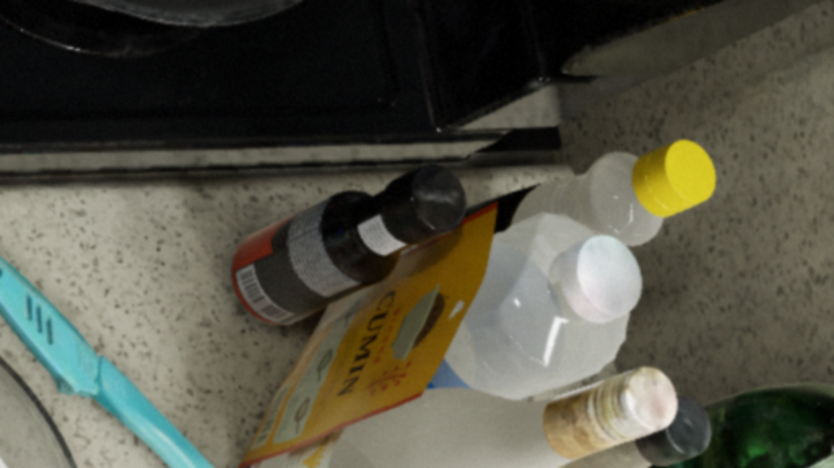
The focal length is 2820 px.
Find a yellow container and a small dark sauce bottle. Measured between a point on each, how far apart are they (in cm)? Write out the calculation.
Yellow container: at (407, 311), depth ≈ 141.7 cm
Small dark sauce bottle: at (278, 275), depth ≈ 145.4 cm
Offset across the image ≈ 6.8 cm
Depth offset = 145.4 - 141.7 = 3.7 cm
Distance = √(offset across the image² + depth offset²) = √(6.8² + 3.7²) = 7.7 cm
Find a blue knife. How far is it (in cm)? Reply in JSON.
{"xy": [44, 322], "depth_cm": 141.5}
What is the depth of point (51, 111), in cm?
139.8
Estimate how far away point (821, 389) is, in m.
1.451
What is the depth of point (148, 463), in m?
1.439
